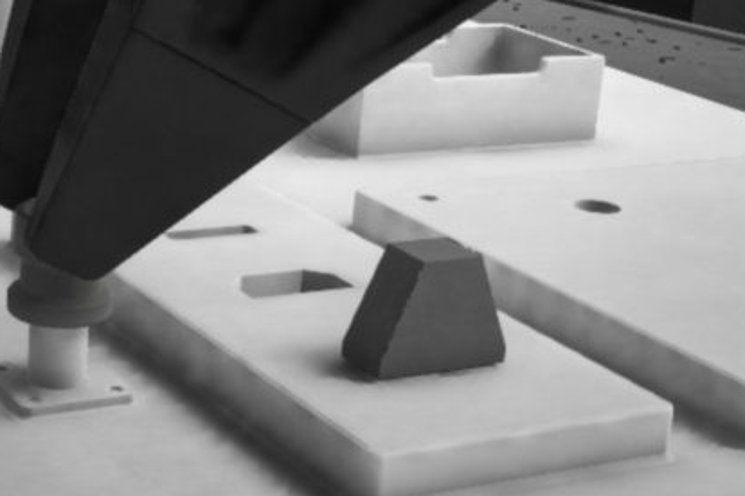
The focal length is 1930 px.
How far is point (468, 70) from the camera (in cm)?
46.8
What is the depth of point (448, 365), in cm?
26.8
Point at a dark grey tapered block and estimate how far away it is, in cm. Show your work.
Pixel: (412, 313)
Endpoints: (352, 316), (492, 297)
Size in pixels = sqrt((492 - 352)^2 + (316 - 297)^2) = 141 px
True size: about 2.0 cm
Distance from the camera = focal length * true size / size in pixels = 1930 * 2.0 / 141 = 27.4 cm
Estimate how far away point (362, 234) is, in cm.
35.8
